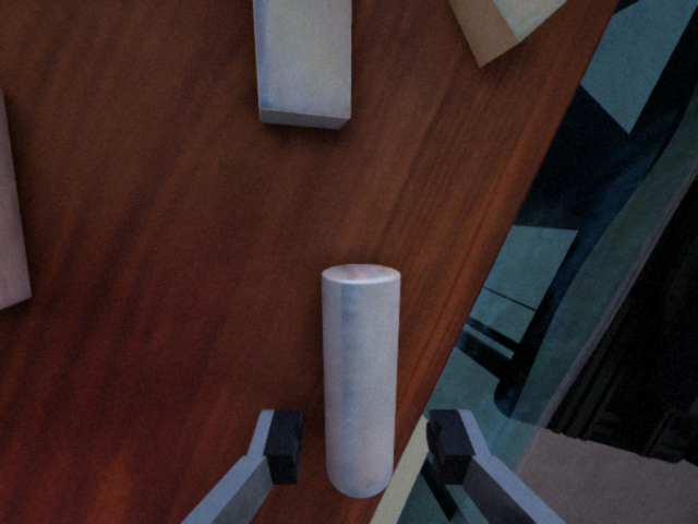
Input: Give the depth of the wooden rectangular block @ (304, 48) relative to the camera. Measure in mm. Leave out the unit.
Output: 81
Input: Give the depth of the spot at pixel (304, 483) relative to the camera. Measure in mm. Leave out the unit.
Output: 132
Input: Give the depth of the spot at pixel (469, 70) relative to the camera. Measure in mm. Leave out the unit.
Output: 113
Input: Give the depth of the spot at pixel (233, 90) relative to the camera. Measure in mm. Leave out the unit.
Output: 90
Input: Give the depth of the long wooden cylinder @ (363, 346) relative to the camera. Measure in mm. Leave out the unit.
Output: 92
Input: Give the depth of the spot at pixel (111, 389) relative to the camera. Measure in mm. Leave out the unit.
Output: 98
